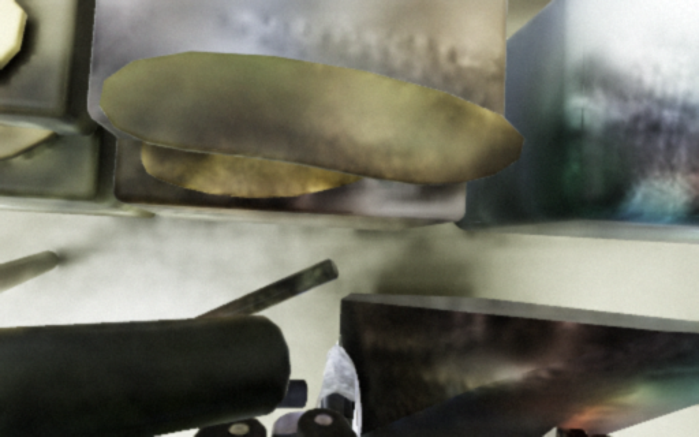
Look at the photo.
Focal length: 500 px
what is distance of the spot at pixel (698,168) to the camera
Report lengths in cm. Around 16.9 centimeters.
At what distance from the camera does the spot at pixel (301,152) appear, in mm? Roughly 135 millimeters.
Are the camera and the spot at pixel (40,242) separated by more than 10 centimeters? yes
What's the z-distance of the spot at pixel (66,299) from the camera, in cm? About 24.5 centimeters.
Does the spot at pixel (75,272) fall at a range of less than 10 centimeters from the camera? no
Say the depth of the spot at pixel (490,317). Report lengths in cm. Roughly 11.5 centimeters from the viewpoint.
